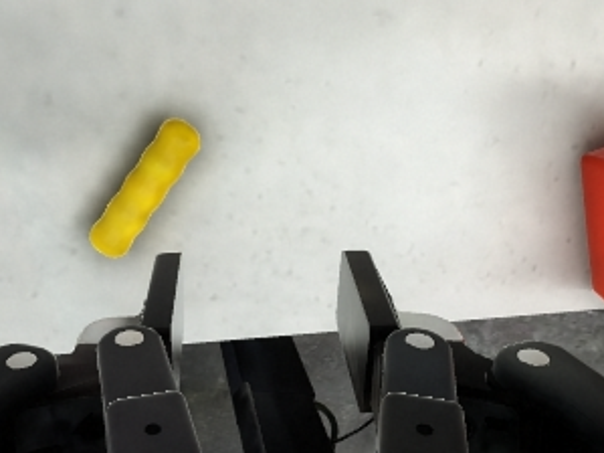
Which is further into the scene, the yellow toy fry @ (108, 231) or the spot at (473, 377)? yellow toy fry @ (108, 231)
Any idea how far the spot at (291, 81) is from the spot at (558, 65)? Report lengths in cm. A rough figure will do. 10
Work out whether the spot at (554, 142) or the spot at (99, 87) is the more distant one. spot at (554, 142)
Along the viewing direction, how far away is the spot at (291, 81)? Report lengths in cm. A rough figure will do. 23
